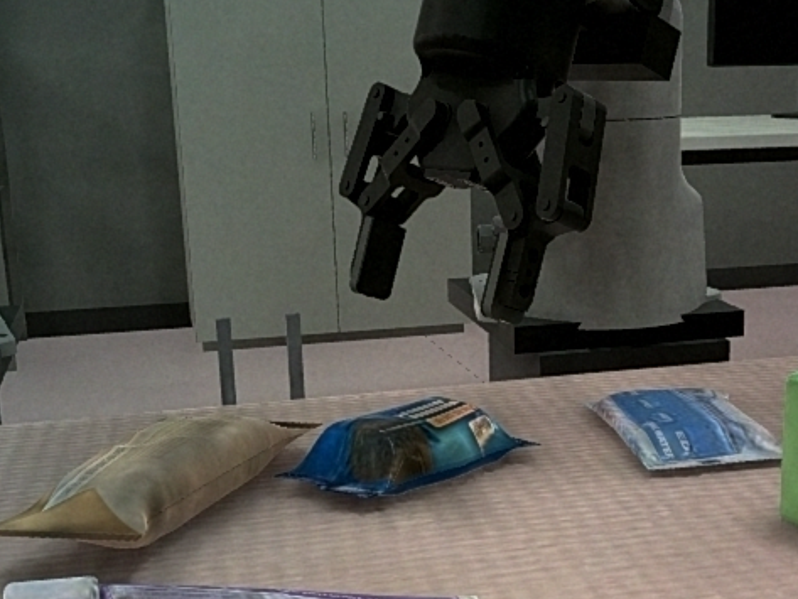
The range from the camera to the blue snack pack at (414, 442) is 60.1 cm.
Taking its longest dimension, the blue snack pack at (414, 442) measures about 10.6 cm.
